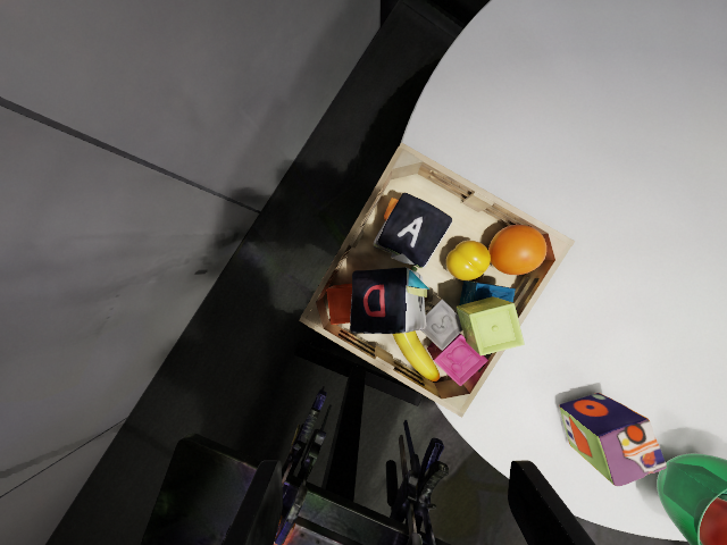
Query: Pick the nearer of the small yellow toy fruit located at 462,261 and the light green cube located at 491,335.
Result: light green cube
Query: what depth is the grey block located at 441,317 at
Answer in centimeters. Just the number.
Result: 35.5
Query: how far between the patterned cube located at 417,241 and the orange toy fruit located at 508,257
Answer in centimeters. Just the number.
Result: 13.2
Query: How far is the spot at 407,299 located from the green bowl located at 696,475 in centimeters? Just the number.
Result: 49.4
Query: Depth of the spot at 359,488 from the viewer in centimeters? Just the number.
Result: 119.7
